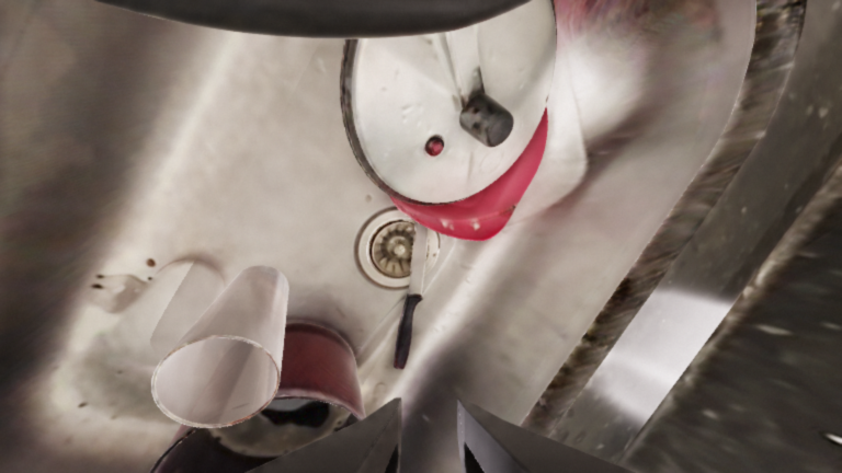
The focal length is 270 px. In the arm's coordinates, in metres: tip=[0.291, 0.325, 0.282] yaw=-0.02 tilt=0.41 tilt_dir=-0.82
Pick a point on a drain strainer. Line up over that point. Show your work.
Drain strainer: at (399, 245)
Where the gripper would land: (368, 247)
Gap right in the picture ≈ 0.032 m
Gap up in the picture ≈ 0.001 m
Picture right, in the arm's axes = (cos(yaw), sin(yaw)) = (cos(-0.02), sin(-0.02)) = (1.000, -0.020)
Picture up, in the arm's axes = (-sin(yaw), cos(yaw)) = (0.020, 1.000)
Move = gap right × picture right + gap up × picture up = 0.032 × (1.000, -0.020) + 0.001 × (0.020, 1.000) = (0.032, 0.000) m
New position = tip + move = (0.291, 0.325) + (0.032, 0.000) = (0.323, 0.325) m
Length of the move = √(0.032² + 0.000²) = 0.032 m
Already lined up (within 0.02 m)? 0.032 ≥ 0.02, so no
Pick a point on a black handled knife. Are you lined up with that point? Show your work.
Black handled knife: at (421, 257)
Where the gripper would land: (368, 247)
Gap right in the picture ≈ 0.056 m
Gap up in the picture ≈ -0.016 m
Picture right, in the arm's axes = (cos(yaw), sin(yaw)) = (cos(-0.02), sin(-0.02)) = (1.000, -0.020)
Picture up, in the arm's axes = (-sin(yaw), cos(yaw)) = (0.020, 1.000)
Move = gap right × picture right + gap up × picture up = 0.056 × (1.000, -0.020) + (-0.016) × (0.020, 1.000) = (0.056, -0.017) m
New position = tip + move = (0.291, 0.325) + (0.056, -0.017) = (0.347, 0.308) m
Length of the move = √(0.056² + (-0.017)²) = 0.059 m
Lined up (within 0.02 m)? 0.059 ≥ 0.02, so no
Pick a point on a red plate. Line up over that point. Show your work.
Red plate: at (492, 208)
Where the gripper would land: (368, 247)
Gap right in the picture ≈ 0.135 m
Gap up in the picture ≈ 0.038 m
Picture right, in the arm's axes = (cos(yaw), sin(yaw)) = (cos(-0.02), sin(-0.02)) = (1.000, -0.020)
Picture up, in the arm's axes = (-sin(yaw), cos(yaw)) = (0.020, 1.000)
Move = gap right × picture right + gap up × picture up = 0.135 × (1.000, -0.020) + 0.038 × (0.020, 1.000) = (0.136, 0.035) m
New position = tip + move = (0.291, 0.325) + (0.136, 0.035) = (0.427, 0.360) m
Length of the move = √(0.136² + 0.035²) = 0.140 m
Already lined up (within 0.02 m)? 0.140 ≥ 0.02, so no
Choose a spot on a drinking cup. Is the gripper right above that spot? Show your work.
Drinking cup: at (205, 392)
Where the gripper would land: (368, 247)
Gap right in the picture ≈ -0.118 m
Gap up in the picture ≈ -0.054 m
Picture right, in the arm's axes = (cos(yaw), sin(yaw)) = (cos(-0.02), sin(-0.02)) = (1.000, -0.020)
Picture up, in the arm's axes = (-sin(yaw), cos(yaw)) = (0.020, 1.000)
Move = gap right × picture right + gap up × picture up = -0.118 × (1.000, -0.020) + (-0.054) × (0.020, 1.000) = (-0.119, -0.052) m
New position = tip + move = (0.291, 0.325) + (-0.119, -0.052) = (0.172, 0.273) m
Length of the move = √((-0.119)² + (-0.052)²) = 0.130 m
Lined up (within 0.02 m)? 0.130 ≥ 0.02, so no
